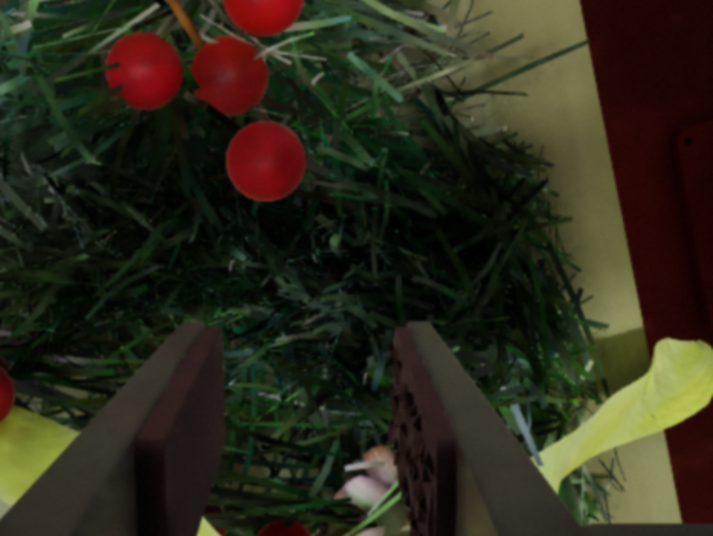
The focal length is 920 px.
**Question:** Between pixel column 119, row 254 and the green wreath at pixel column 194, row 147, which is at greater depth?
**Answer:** green wreath at pixel column 194, row 147

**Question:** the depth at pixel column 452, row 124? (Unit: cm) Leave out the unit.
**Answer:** 20.5

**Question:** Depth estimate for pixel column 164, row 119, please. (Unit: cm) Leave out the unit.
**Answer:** 17.8

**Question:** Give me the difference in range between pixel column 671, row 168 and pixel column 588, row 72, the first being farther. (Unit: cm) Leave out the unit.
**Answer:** 50.7

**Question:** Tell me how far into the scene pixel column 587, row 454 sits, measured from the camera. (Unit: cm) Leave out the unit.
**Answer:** 21.3

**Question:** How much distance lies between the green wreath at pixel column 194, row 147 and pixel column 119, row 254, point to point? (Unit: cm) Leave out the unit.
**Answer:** 4.1

